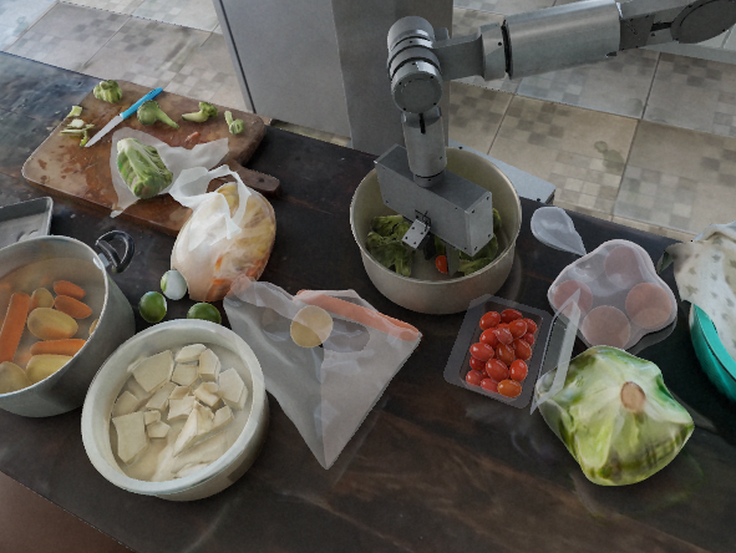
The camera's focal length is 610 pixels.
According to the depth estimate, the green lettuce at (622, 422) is 70 cm from the camera.
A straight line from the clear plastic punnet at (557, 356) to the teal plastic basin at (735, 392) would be 21 cm long.
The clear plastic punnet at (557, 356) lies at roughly 81 cm from the camera.
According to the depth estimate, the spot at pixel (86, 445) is 73 cm from the camera.
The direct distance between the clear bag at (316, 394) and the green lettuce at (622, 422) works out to 37 cm.
